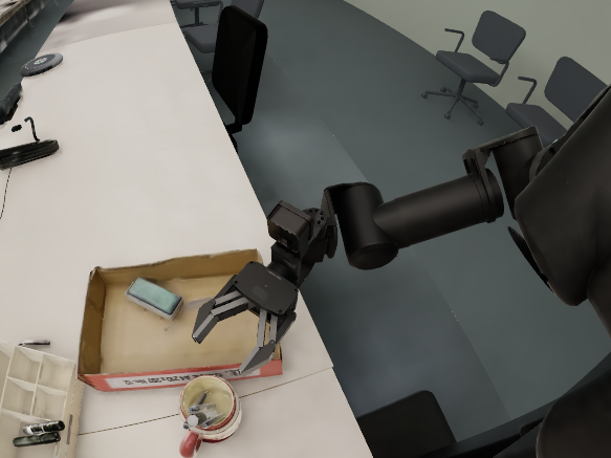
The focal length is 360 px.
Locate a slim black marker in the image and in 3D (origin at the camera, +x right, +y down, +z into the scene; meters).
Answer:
(41, 439), at (-0.388, 0.313, 0.371)

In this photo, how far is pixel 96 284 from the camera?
60.0 centimetres

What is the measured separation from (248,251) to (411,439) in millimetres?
849

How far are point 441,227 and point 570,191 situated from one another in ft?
1.088

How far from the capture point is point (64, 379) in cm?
47.3

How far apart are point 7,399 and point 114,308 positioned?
0.275m

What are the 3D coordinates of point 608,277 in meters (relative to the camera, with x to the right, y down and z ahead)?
(0.164, 0.024, 0.147)

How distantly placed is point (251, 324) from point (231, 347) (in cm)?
5.8

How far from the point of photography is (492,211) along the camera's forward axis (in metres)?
0.473

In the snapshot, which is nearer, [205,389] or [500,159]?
[500,159]

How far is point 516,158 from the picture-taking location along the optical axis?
0.426 metres

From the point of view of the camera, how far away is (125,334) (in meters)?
0.583

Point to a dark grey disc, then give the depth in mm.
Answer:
(37, 68), 1256 mm

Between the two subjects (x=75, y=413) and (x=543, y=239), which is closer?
(x=543, y=239)

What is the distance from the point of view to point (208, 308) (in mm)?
441

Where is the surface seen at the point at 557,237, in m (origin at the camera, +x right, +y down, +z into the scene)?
(0.144, 0.003, 0.173)

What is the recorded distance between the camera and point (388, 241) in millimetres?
498

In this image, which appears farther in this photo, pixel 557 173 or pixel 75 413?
pixel 75 413

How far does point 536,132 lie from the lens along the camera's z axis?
0.419 metres
